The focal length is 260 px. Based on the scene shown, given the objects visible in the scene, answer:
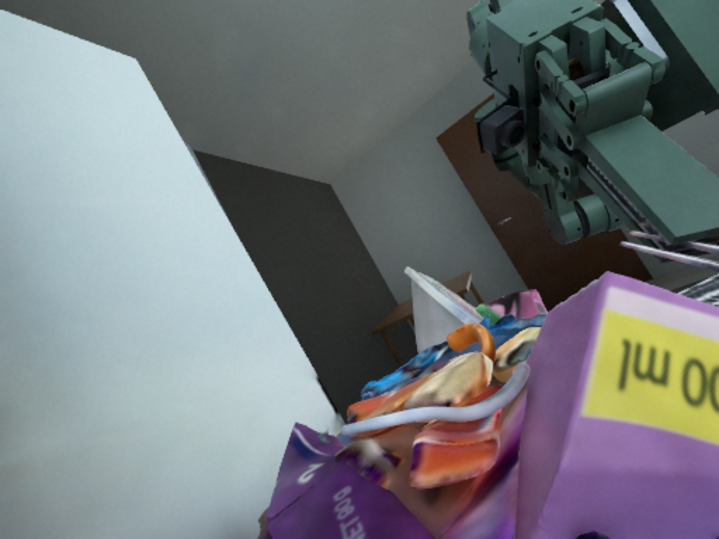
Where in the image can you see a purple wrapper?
(309,447)

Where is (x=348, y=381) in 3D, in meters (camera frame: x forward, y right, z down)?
(1.868, -0.076, 0.803)

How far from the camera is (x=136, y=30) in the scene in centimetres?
107.2

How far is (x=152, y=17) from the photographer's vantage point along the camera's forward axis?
3.481 ft

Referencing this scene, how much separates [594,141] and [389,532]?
0.193 m

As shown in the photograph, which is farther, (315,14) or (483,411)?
(315,14)

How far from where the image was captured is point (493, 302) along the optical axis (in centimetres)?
45.2

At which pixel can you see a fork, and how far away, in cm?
(701, 263), 9.7 cm

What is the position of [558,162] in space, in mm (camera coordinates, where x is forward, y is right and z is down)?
(170, 130, -70)

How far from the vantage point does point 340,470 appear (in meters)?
0.101

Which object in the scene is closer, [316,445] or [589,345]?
[589,345]

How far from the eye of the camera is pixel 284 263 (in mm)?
1931

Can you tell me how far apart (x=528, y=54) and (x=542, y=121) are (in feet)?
0.149

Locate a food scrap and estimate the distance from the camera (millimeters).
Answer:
(436, 388), 114 millimeters

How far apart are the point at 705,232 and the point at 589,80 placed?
105 mm

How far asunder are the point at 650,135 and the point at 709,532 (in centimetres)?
15.4

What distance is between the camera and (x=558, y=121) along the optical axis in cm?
15.4

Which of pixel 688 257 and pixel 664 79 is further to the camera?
pixel 664 79

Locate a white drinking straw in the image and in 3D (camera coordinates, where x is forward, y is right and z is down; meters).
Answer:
(466, 416), at (0.084, 0.035, 0.047)

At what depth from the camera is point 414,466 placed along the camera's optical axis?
7.7 cm

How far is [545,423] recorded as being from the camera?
6.5 centimetres

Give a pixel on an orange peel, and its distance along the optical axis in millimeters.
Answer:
(471, 330), 165 millimeters
